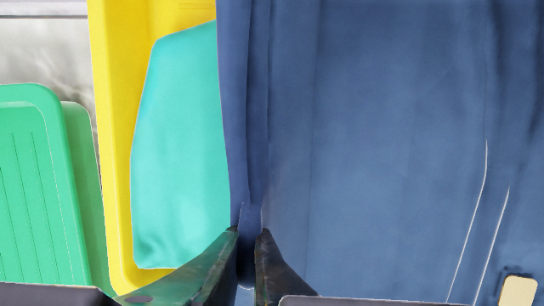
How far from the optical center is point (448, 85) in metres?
0.203

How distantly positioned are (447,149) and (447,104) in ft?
0.089

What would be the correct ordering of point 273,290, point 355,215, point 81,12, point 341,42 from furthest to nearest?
1. point 81,12
2. point 355,215
3. point 341,42
4. point 273,290

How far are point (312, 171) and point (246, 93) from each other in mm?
69

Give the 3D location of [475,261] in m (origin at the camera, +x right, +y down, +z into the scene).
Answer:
(0.129, 0.069, 0.223)

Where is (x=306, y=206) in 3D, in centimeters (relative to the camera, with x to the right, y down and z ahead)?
(1.9, 3.0, 19.9)

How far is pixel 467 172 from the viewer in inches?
8.39

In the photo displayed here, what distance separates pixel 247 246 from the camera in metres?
0.129

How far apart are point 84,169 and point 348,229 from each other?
209 mm

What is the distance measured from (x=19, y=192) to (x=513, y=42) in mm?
392

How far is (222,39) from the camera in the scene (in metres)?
0.143

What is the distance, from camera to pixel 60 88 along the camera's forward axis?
29.6 cm

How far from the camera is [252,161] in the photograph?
0.150 metres

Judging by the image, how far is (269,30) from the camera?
0.522 feet

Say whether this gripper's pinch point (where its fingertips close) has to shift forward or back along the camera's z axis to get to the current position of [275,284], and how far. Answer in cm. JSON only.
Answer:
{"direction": "back", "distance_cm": 4.9}

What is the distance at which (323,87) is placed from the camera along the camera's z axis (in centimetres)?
19.3

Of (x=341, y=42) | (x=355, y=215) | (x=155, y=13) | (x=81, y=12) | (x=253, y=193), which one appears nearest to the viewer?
(x=253, y=193)

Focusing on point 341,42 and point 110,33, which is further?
point 110,33

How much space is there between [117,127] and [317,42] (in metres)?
0.144

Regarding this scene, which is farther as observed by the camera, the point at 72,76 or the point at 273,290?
the point at 72,76

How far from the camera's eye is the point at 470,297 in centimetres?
22.7

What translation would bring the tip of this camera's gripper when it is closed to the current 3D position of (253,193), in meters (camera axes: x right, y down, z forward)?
(0.001, -0.012, 0.007)

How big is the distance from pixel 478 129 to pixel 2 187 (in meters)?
0.381

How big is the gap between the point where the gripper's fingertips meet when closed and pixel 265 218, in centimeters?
1.6

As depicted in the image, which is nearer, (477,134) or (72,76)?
(477,134)

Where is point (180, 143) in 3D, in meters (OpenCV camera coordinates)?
(-0.060, -0.006, 0.230)

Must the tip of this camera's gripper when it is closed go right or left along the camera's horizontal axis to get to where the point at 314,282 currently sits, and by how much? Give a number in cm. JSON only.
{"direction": "right", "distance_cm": 3.4}
